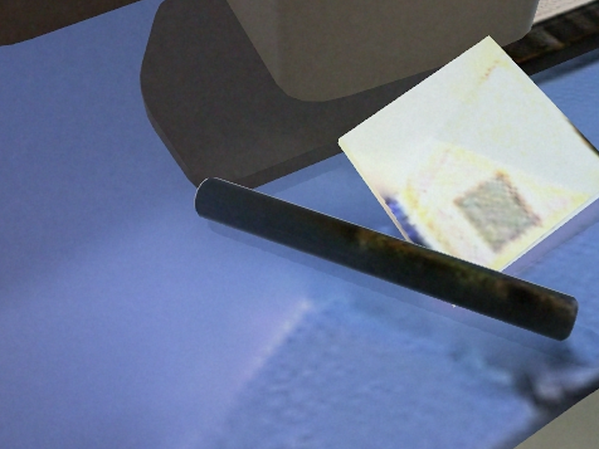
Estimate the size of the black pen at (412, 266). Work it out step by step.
Physical span: about 13.0 cm
Opposite edges: (195, 194), (575, 321)
Span in pixels = sqrt((575 - 195)^2 + (321 - 194)^2) = 401 px
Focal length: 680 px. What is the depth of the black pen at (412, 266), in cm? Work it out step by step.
Distance from the camera = focal length * physical span / span in pixels = 680 * 13.0 / 401 = 22.0 cm
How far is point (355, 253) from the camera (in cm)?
22.3
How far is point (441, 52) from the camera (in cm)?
29.1
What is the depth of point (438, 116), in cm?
26.9
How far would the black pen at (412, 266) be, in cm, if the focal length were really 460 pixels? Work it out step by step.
Distance from the camera = focal length * physical span / span in pixels = 460 * 13.0 / 401 = 14.9 cm
